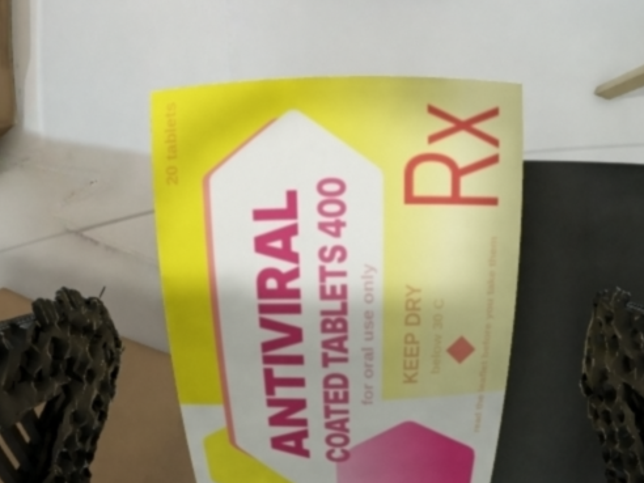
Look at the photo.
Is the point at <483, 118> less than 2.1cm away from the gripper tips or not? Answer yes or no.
no
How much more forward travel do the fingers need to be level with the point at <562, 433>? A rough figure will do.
2cm more.
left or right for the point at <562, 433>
Should be right.
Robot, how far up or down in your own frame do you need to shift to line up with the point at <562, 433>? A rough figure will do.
Estimate: 5cm down.
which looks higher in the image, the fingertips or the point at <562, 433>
The fingertips are higher in the image.
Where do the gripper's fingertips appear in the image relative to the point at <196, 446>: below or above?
The gripper's fingertips appear above the point at <196, 446> in the image.
